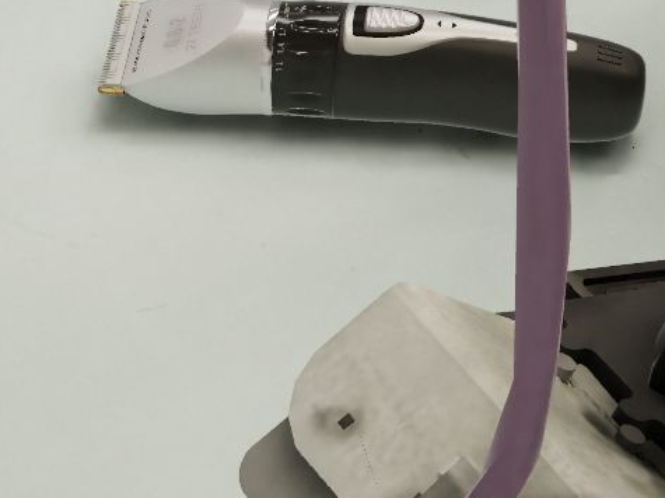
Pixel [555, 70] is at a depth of 0.358 meters.
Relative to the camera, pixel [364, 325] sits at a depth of 0.451 meters.
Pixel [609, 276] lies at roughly 0.549 meters from the camera.
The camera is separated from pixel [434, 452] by 0.437 meters.
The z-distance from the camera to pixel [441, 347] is 0.445 meters.
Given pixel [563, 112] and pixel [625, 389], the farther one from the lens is pixel [625, 389].
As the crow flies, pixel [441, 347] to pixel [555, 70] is 0.097 meters.
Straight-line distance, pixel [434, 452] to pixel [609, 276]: 0.122 meters.
